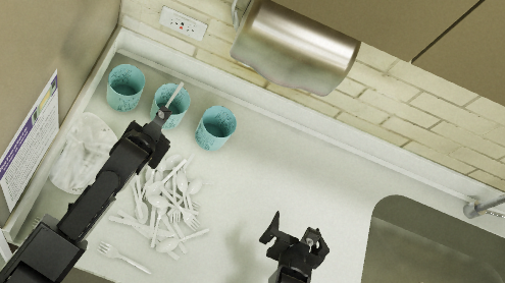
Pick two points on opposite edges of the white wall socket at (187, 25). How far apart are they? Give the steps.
Real size ≈ 12.0 cm
Edges: (160, 13), (204, 33)
Apparent size = √((204 − 160)² + (33 − 13)²) = 48 px
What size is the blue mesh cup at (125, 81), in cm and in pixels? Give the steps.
Real size ≈ 12.7 cm
Edges: (125, 64), (125, 111)
Apparent size = 111 − 64 = 47 px
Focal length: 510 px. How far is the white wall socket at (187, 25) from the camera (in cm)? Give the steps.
Depth = focal length × real size / apparent size = 510 × 12.0 / 48 = 127.5 cm
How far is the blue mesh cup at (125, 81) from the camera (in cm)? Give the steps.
Depth = focal length × real size / apparent size = 510 × 12.7 / 47 = 137.8 cm
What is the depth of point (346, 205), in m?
1.446
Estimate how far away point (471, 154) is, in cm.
140.2
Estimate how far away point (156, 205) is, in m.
1.244
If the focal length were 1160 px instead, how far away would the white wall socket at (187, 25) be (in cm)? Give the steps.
Depth = focal length × real size / apparent size = 1160 × 12.0 / 48 = 290.0 cm
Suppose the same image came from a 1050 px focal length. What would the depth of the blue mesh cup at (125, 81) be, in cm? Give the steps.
Depth = focal length × real size / apparent size = 1050 × 12.7 / 47 = 283.7 cm
